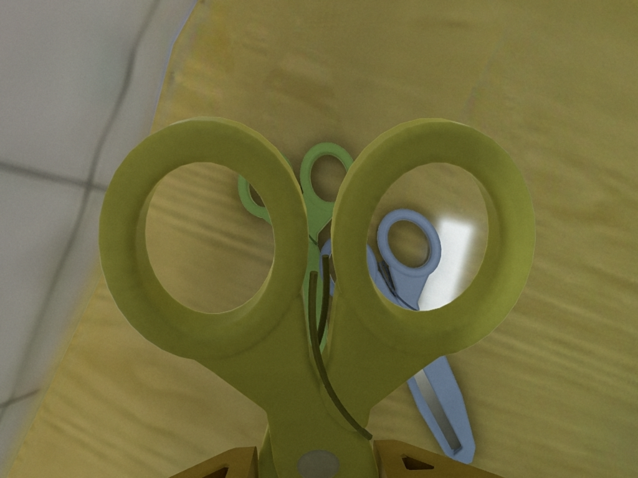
Question: What is the distance between the yellow scissors at [329, 388] and the spot at [336, 457], measured point to point? Use millimetres.
Answer: 15

Question: How far off is the spot at [506, 266] from whoever took this picture? Use millimetres.
Answer: 65

Question: Quick sanity check: the yellow scissors at [329, 388] more than 150 mm out from the camera?
Answer: Nope

Question: Between the spot at [308, 379] and the spot at [506, 266], what's the distance? Use millimetres.
Answer: 35

Question: distance from camera to the spot at [319, 475]? Use millimetres.
Answer: 79

Question: I'd like to know the distance between the spot at [119, 216] and the spot at [179, 340]. Use millimetres.
Answer: 21

